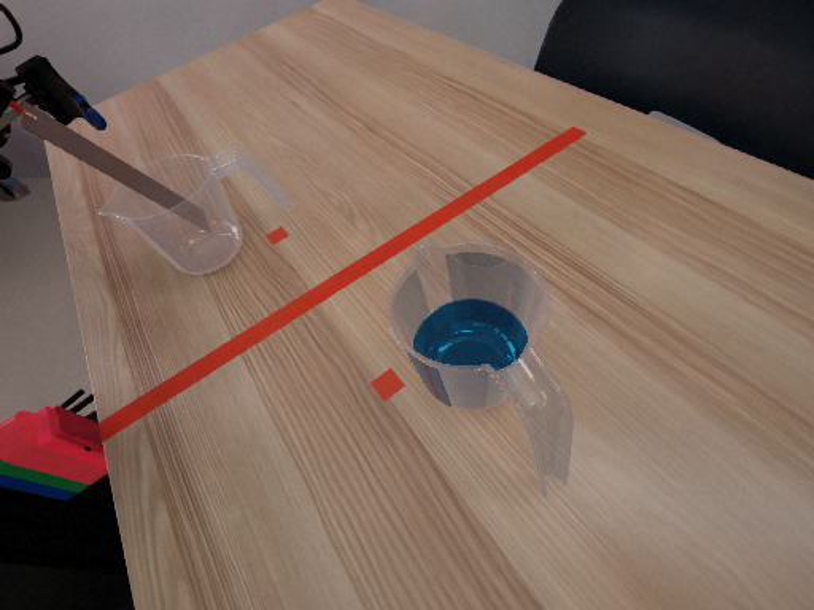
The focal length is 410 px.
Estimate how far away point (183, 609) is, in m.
0.25
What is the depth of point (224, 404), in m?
0.33
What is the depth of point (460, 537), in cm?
24.6
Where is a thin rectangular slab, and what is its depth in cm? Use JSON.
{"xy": [80, 150], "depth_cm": 31.5}
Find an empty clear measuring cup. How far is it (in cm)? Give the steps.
Position in the image: (191, 242)
Edge pixels: (156, 160), (235, 253)
Size in the image = √((235 − 156)² + (253 − 160)²) = 122 px
Real size ≈ 11.2 cm
Distance from the camera = focal length × real size ÷ size in the image = 410 × 11.2 ÷ 122 = 37.6 cm
